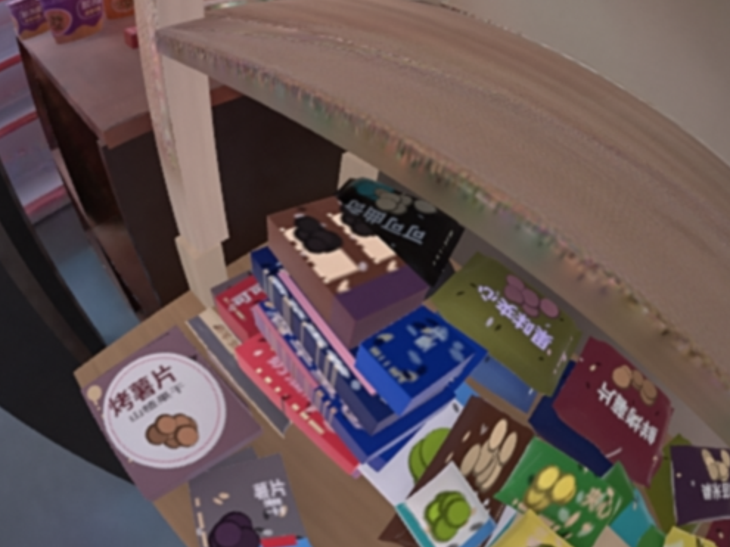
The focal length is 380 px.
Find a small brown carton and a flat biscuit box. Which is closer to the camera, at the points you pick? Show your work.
Small brown carton: at (375, 298), depth ≈ 20.7 cm
Flat biscuit box: at (170, 434), depth ≈ 28.0 cm
Depths: 20.7 < 28.0
Closer: small brown carton
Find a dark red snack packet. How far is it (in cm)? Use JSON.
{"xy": [615, 389], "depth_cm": 34.0}
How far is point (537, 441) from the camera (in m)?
0.23
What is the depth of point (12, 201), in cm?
55.1
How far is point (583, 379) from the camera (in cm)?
35.6
